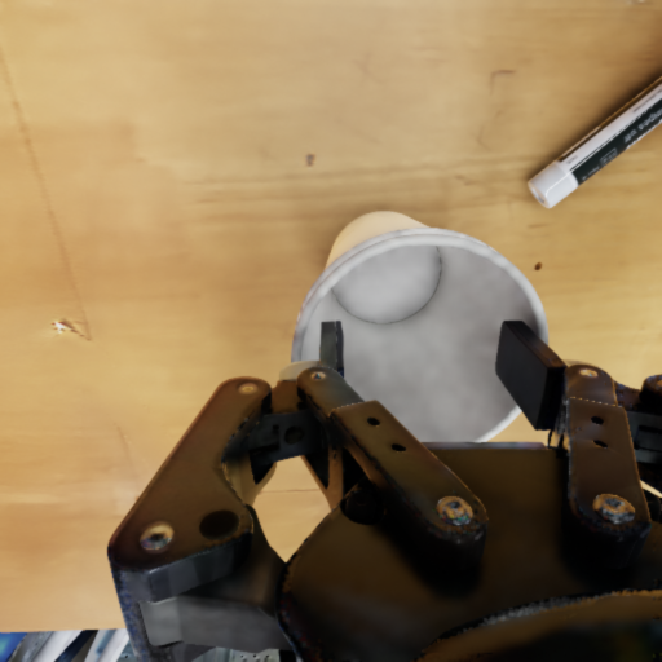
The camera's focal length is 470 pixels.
<question>Tell me the distance from the viewpoint to the spot at (588,538).
A) 0.08 m B) 0.05 m</question>
<answer>A)</answer>
<question>Assess if the spot at (325,557) is at a larger distance from the camera than the spot at (128,16).
A) No B) Yes</question>
<answer>A)</answer>
<question>When you look at this picture and think about how far things are from the camera, which would you say is nearer, the spot at (647,424) or the spot at (206,332)?
A) the spot at (206,332) B) the spot at (647,424)</question>
<answer>B)</answer>
<question>Can you tell how far the spot at (398,100) is from the camera?
A) 0.14 m B) 0.23 m C) 0.09 m D) 0.38 m</question>
<answer>B)</answer>
<question>What distance separates the spot at (477,110) from the camera?
A) 0.45 m B) 0.24 m C) 0.87 m</question>
<answer>B)</answer>
